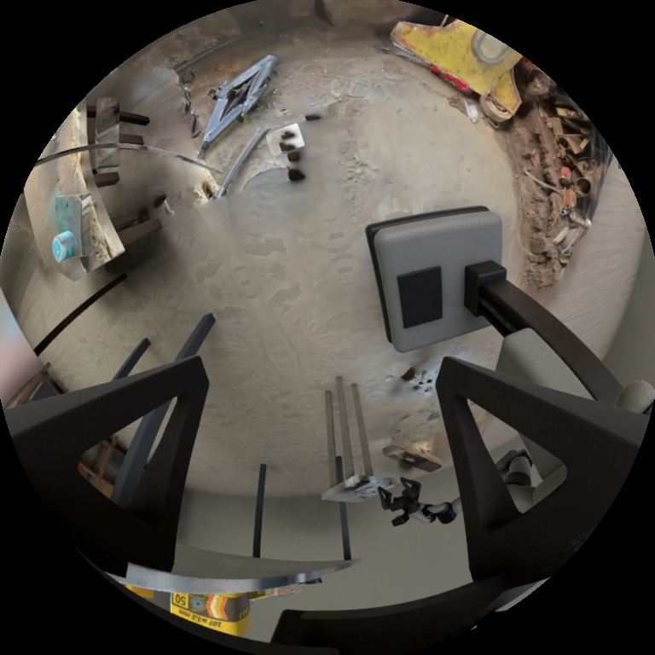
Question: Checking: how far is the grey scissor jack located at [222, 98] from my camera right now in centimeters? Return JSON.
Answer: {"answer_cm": 42.6}

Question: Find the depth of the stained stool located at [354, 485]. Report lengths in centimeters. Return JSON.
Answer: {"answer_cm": 67.9}

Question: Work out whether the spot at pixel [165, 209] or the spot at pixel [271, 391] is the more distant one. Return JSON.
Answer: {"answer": "spot at pixel [271, 391]"}

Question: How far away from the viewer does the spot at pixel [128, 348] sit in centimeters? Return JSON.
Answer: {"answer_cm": 101.2}

